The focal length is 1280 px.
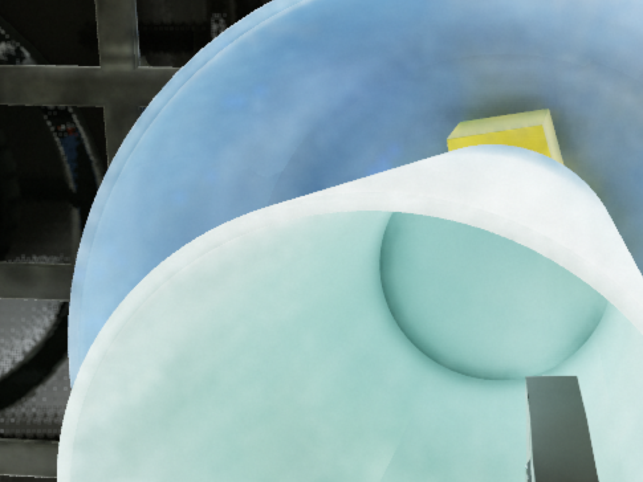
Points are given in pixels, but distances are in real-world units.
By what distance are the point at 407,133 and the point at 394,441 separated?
3.24 inches

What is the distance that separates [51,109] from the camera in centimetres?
39.4

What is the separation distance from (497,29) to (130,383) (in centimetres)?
13.9

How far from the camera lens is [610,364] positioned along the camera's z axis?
25.3 centimetres

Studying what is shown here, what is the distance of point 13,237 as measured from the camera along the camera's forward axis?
0.405 m

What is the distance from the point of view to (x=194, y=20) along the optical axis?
38.0 cm

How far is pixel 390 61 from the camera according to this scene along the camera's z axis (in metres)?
0.293

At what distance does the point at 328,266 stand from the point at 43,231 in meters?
0.174

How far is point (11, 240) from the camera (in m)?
0.405

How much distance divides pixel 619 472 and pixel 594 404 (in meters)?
0.033

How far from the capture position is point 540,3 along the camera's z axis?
0.270m

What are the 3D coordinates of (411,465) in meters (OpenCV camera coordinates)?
(0.018, 0.044, 0.250)

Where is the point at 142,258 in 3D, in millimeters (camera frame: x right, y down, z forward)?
(-39, 4, 285)

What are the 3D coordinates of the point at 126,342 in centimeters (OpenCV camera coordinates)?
(-2.5, 1.3, 17.0)

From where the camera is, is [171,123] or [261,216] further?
[171,123]

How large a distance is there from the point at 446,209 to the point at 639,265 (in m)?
0.162

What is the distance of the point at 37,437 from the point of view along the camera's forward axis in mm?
426

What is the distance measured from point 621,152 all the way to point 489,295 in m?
0.048

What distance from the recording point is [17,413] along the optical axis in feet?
1.395
